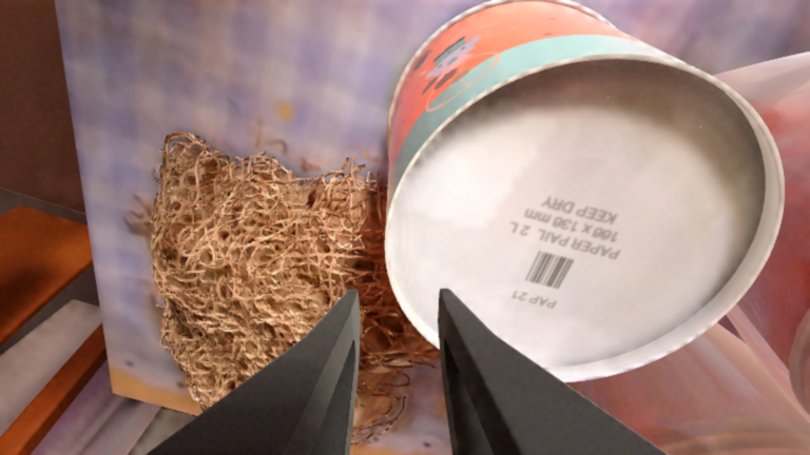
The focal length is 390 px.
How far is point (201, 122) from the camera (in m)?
0.269
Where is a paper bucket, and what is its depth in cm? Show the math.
Position in the image: (631, 235)
Edge pixels: (387, 144), (774, 245)
Size in pixels = √((774 − 387)² + (245 − 144)²) = 400 px
Physical size ≈ 14.1 cm
Distance = focal length × physical size ÷ size in pixels = 390 × 14.1 ÷ 400 = 13.7 cm
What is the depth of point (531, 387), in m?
0.061
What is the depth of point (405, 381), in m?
0.383
